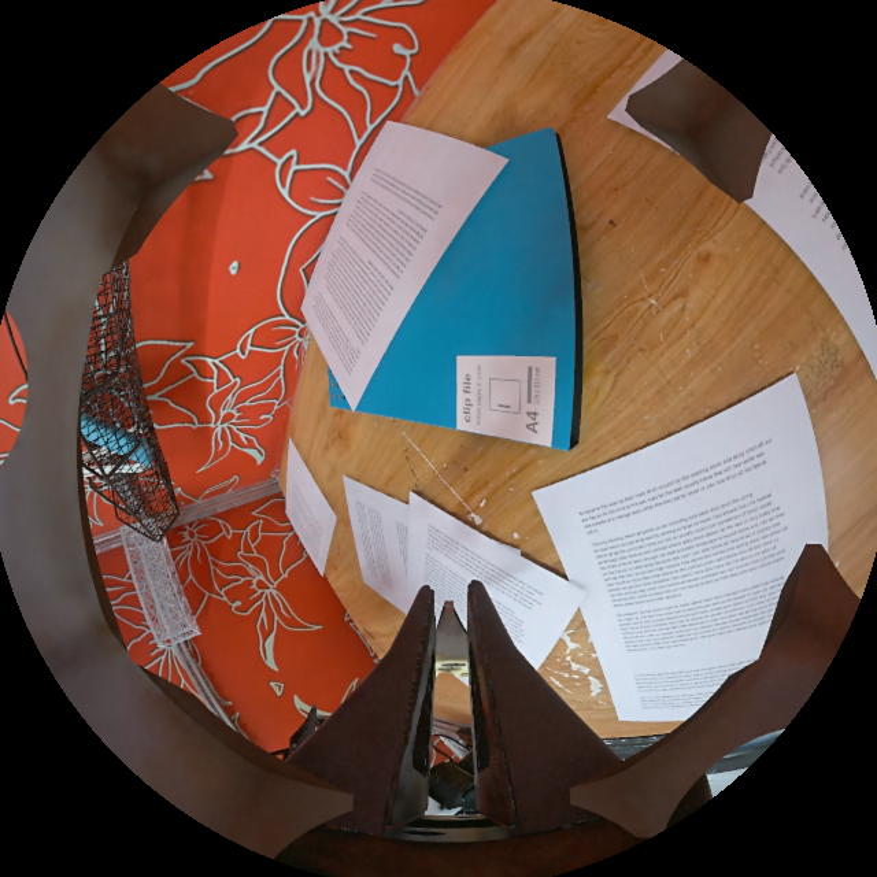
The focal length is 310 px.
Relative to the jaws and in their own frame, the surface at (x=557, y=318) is 66 mm to the right, 82 mm up and 126 mm forward.
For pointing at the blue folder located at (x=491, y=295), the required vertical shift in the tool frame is up.
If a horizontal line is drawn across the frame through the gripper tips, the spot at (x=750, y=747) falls below it.
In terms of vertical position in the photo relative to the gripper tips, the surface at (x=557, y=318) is further up.
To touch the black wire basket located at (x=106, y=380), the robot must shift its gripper 288 mm to the left, 69 mm up and 89 mm forward.
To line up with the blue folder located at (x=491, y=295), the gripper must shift right.
